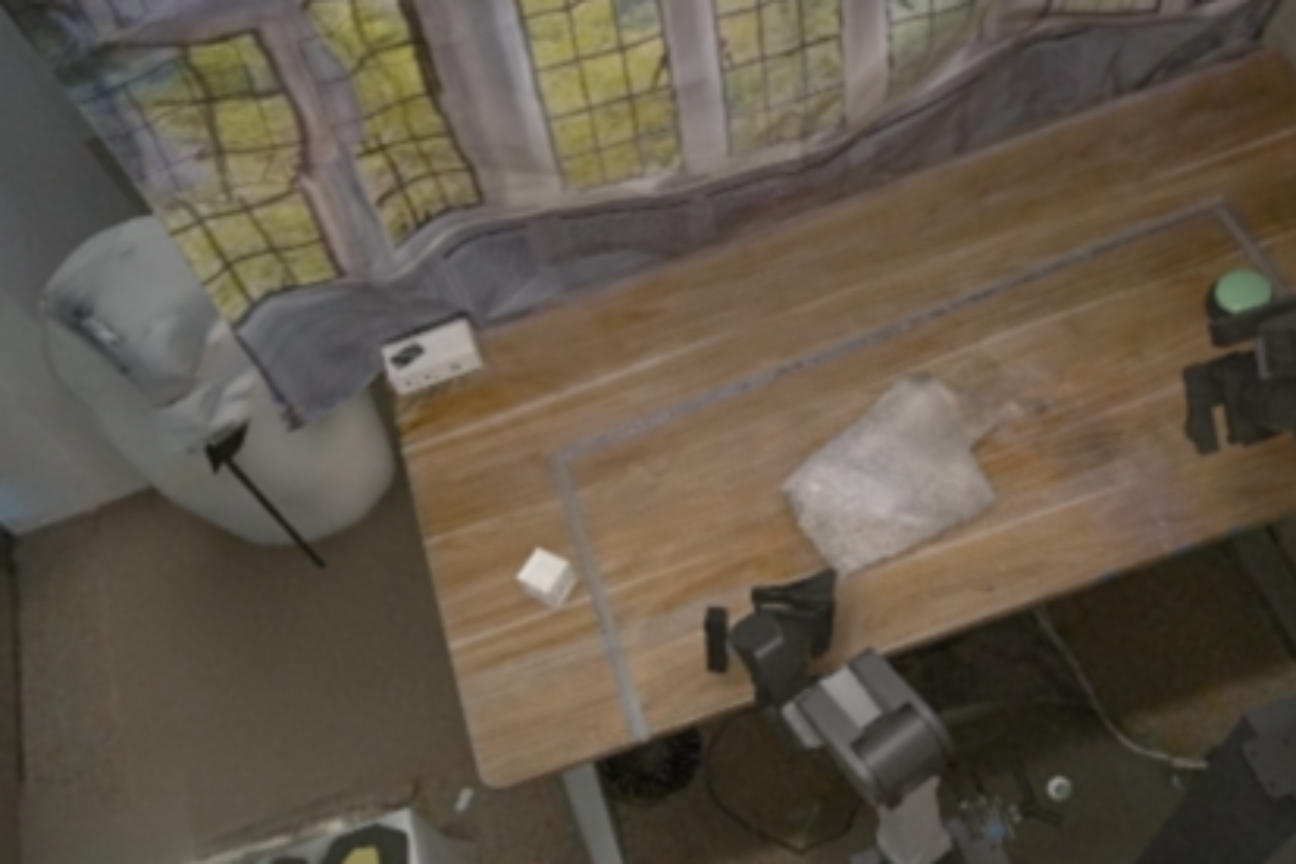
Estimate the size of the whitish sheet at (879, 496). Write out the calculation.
Physical size ≈ 32.3 cm
Endpoints: (818, 550), (988, 403)
Size in pixels = √((988 − 818)² + (550 − 403)²) = 225 px
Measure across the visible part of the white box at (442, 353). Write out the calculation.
Physical size ≈ 14.0 cm
Endpoints: (388, 372), (475, 343)
Size in pixels = √((475 − 388)² + (372 − 343)²) = 92 px
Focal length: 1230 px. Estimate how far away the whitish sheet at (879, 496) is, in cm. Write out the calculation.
Depth = focal length × physical size ÷ size in pixels = 1230 × 32.3 ÷ 225 = 176.6 cm
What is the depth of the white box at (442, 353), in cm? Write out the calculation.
Depth = focal length × physical size ÷ size in pixels = 1230 × 14.0 ÷ 92 = 187.2 cm
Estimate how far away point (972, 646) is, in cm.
247.7
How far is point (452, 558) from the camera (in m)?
1.76
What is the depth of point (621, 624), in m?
1.67
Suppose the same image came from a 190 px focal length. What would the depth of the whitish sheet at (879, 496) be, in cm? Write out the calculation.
Depth = focal length × physical size ÷ size in pixels = 190 × 32.3 ÷ 225 = 27.3 cm
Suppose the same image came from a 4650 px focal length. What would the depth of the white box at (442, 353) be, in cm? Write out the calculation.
Depth = focal length × physical size ÷ size in pixels = 4650 × 14.0 ÷ 92 = 707.6 cm
